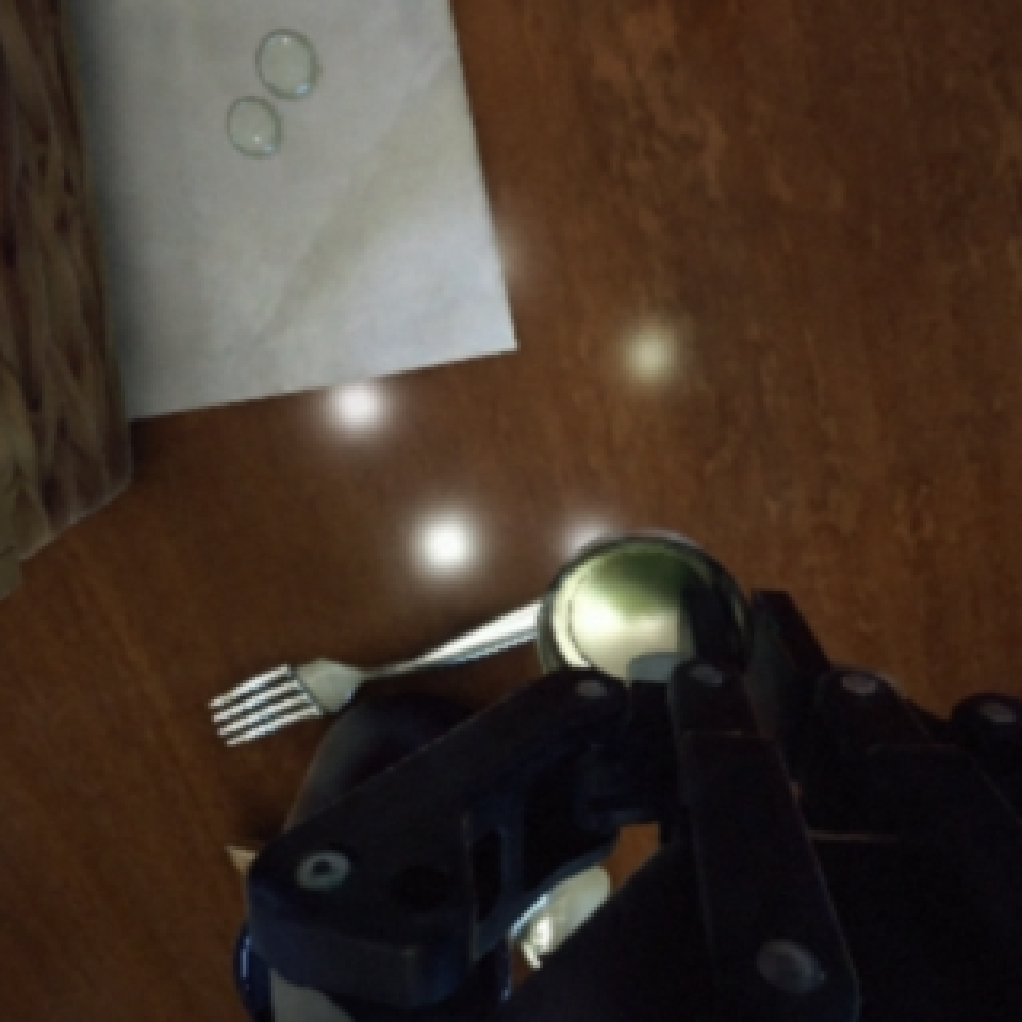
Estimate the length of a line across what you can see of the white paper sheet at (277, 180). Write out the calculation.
Actual span ≈ 12.3 cm
Edges: (99, 211), (478, 147)
Span in the image = √((478 - 99)² + (211 - 147)²) = 384 px
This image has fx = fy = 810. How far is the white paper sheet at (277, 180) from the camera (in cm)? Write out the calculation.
Distance from the camera = focal length × actual span / span in the image = 810 × 12.3 / 384 = 25.9 cm
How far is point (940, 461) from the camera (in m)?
0.296
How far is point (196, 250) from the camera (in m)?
0.264
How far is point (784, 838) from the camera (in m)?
0.083
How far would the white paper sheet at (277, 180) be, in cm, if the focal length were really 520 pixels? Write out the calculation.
Distance from the camera = focal length × actual span / span in the image = 520 × 12.3 / 384 = 16.7 cm
